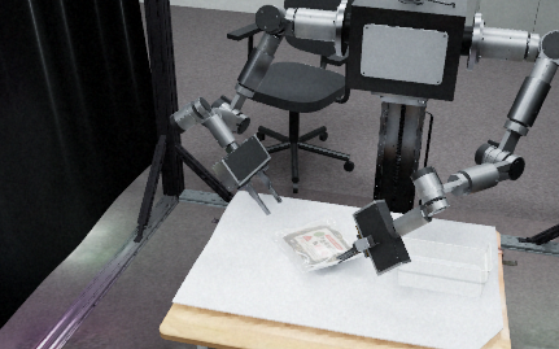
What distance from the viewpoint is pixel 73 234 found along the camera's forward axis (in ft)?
8.88

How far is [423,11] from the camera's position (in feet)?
4.90

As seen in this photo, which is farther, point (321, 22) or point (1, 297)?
point (1, 297)

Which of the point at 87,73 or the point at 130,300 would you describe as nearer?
the point at 130,300

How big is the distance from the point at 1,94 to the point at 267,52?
1063mm

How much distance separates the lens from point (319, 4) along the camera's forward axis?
3111mm

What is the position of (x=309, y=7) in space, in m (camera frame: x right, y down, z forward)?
(0.155, -0.869, 3.149)

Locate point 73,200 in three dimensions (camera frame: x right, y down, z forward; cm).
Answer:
(-87.4, 10.8, 269.9)

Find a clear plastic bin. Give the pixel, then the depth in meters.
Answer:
(431, 269), 1.470 meters

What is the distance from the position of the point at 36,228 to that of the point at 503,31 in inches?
74.89

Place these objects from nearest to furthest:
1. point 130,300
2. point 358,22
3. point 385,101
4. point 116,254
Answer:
point 358,22
point 385,101
point 130,300
point 116,254

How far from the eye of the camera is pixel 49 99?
2482mm

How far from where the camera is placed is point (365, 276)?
5.115ft

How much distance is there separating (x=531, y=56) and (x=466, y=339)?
2.366 feet

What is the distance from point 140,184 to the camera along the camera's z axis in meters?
3.16

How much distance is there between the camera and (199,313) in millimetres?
1486

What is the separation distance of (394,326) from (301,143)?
194.2cm

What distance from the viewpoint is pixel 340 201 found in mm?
3026
